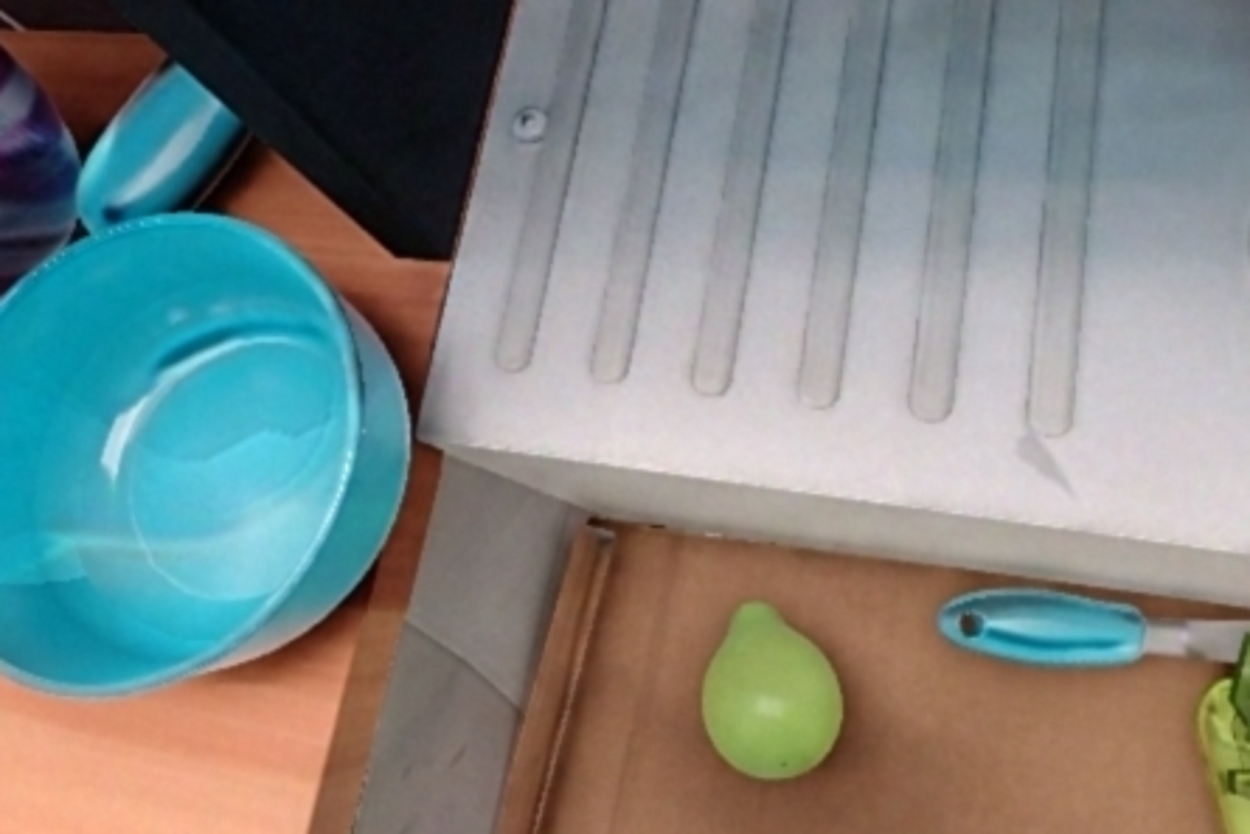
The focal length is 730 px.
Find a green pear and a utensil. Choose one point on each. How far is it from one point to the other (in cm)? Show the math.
Green pear: pixel (782, 703), depth ≈ 17.8 cm
Utensil: pixel (1049, 619), depth ≈ 18.7 cm
Offset across the image ≈ 7.2 cm
Depth offset = 18.7 − 17.8 = 0.9 cm
Distance = √(offset across the image² + depth offset²) = √(7.2² + 0.9²) = 7.3 cm
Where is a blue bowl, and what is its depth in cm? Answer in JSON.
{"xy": [113, 433], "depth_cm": 13.4}
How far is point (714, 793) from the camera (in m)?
0.212
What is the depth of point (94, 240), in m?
0.116
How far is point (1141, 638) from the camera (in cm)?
18.4
